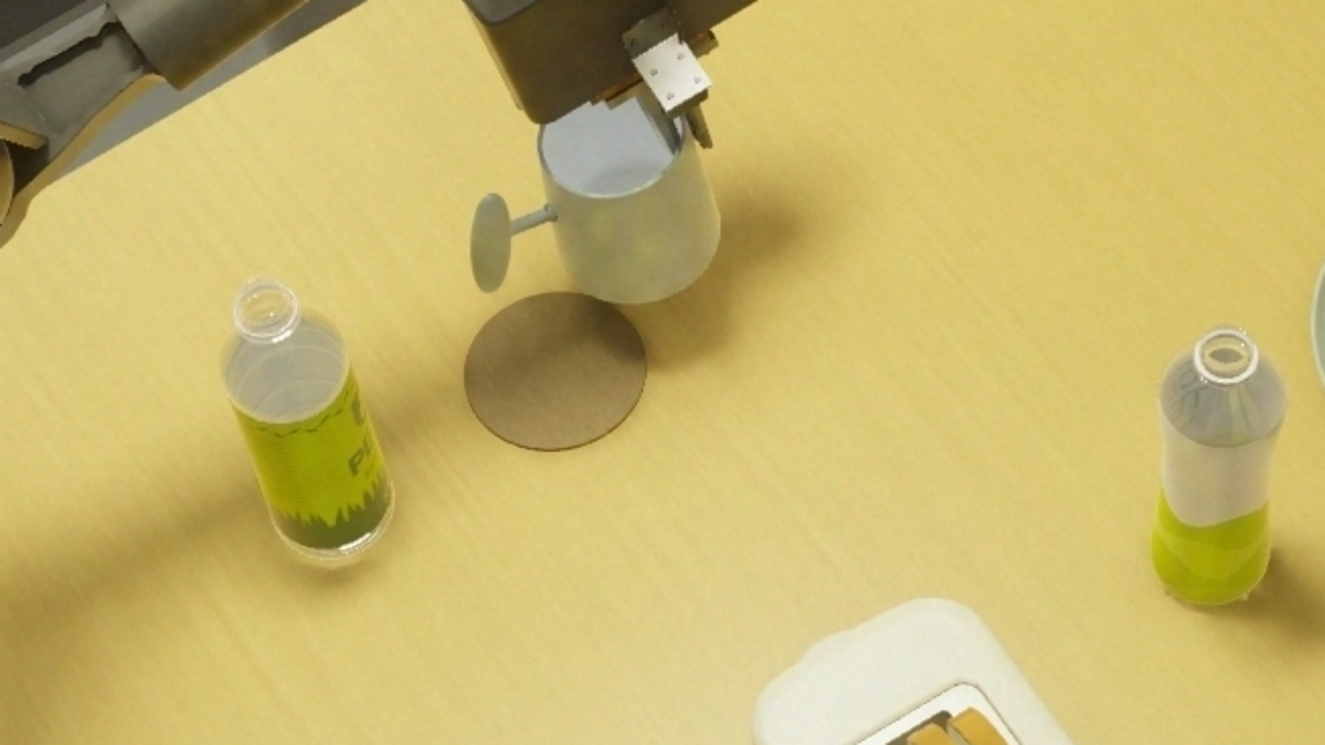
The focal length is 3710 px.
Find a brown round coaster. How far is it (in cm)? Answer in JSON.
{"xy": [532, 393], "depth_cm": 204.8}
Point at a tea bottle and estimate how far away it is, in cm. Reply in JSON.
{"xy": [1236, 446], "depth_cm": 181.2}
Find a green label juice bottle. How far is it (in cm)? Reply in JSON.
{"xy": [351, 491], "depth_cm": 195.6}
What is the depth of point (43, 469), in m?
2.05
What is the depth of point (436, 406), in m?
2.05
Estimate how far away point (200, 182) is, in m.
2.13
